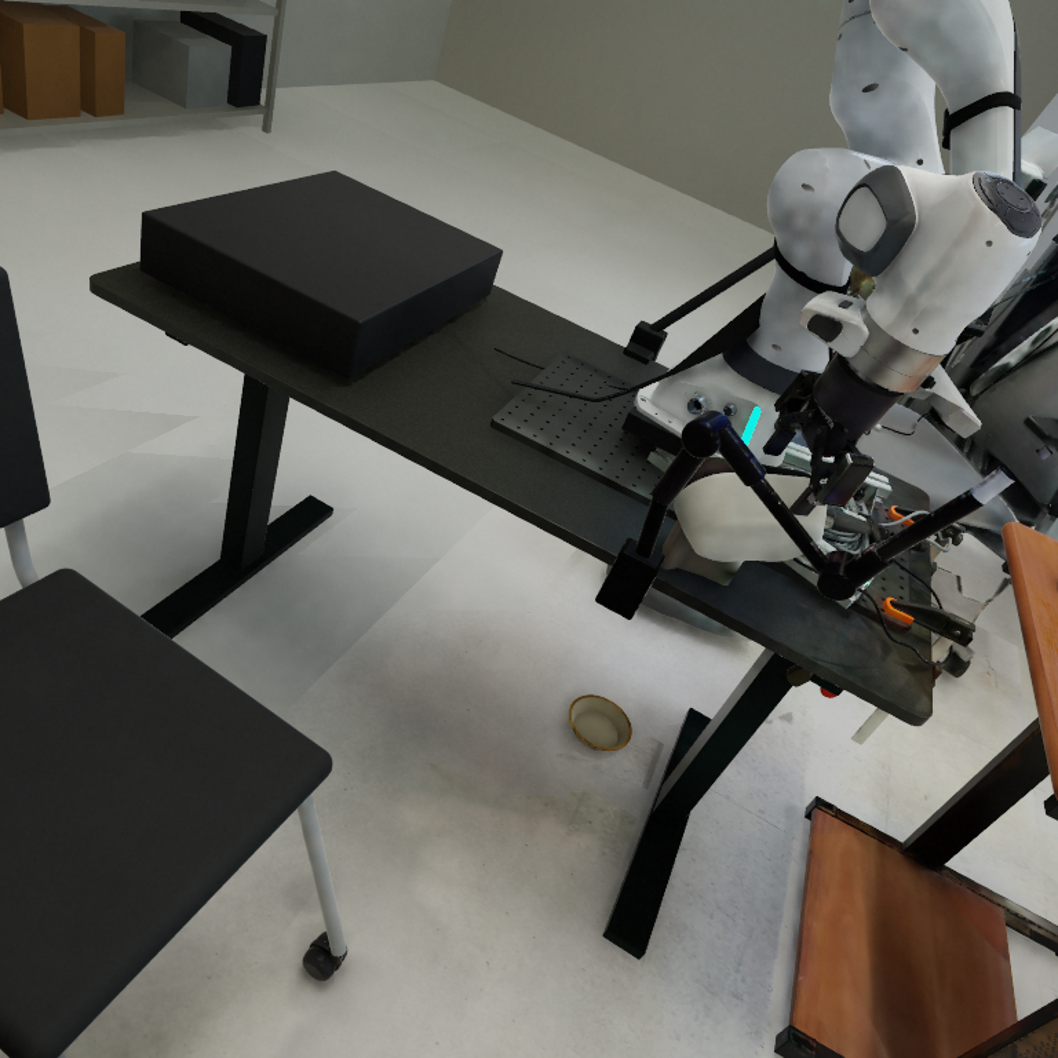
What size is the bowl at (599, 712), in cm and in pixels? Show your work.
True size ≈ 12.6 cm
Edges: (570, 722), (630, 722)
Apparent size = 630 - 570 = 60 px
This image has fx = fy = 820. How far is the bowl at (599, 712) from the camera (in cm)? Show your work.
Depth = focal length * true size / apparent size = 820 * 12.6 / 60 = 172.2 cm
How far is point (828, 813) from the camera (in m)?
1.65
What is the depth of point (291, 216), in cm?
123.9
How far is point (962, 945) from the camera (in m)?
1.50
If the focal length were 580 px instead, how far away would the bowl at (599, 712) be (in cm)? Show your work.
Depth = focal length * true size / apparent size = 580 * 12.6 / 60 = 121.8 cm
